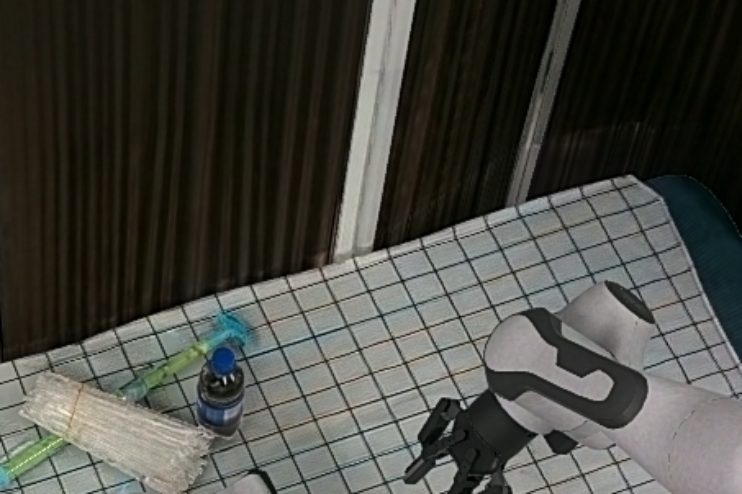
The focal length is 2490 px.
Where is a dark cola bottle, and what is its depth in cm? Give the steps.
Location: (213, 414)
Endpoints: (196, 396), (243, 400)
Span in the image = √((243 − 196)² + (400 − 396)²) = 47 px
Physical span ≈ 5.6 cm
Depth = focal length × physical span ÷ span in the image = 2490 × 5.6 ÷ 47 = 296.7 cm
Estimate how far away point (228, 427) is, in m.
3.009
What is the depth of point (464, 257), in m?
3.206
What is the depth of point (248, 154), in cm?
300.9
